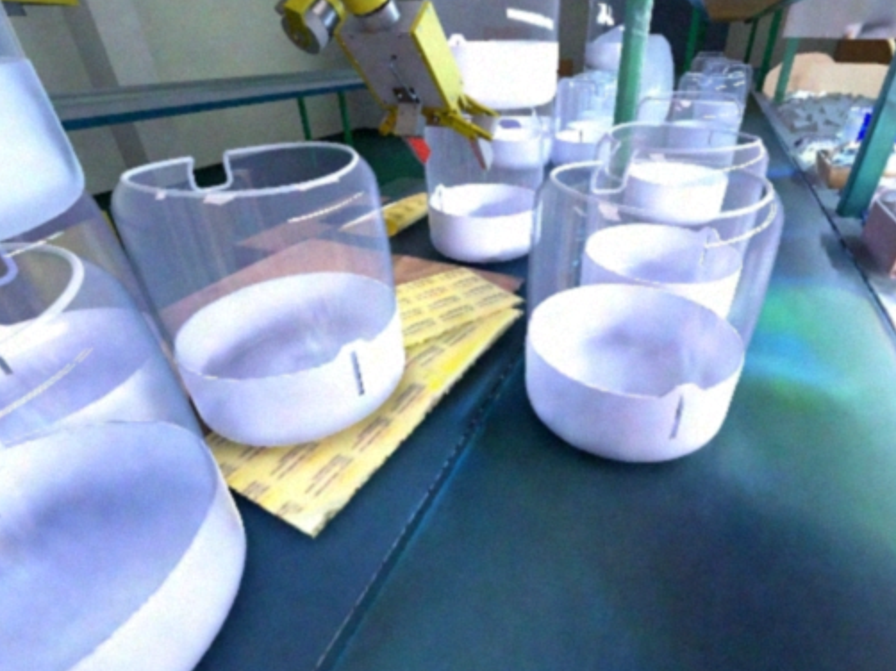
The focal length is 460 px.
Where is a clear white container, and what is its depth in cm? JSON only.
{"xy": [627, 345], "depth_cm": 29.8}
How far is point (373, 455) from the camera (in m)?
0.358
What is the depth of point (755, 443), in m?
0.381
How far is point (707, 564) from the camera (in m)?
0.293
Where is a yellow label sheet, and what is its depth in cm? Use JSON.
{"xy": [463, 304], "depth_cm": 54.5}
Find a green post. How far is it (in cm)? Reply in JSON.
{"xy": [632, 79], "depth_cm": 87.7}
